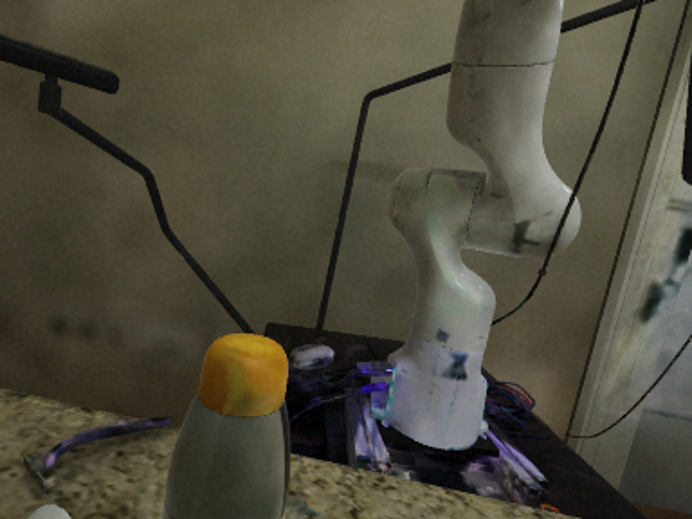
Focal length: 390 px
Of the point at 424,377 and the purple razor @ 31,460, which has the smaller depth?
the purple razor @ 31,460

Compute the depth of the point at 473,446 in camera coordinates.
~58 cm

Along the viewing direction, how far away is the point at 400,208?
~57 cm

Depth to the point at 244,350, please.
~15 cm

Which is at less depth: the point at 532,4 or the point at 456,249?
the point at 532,4

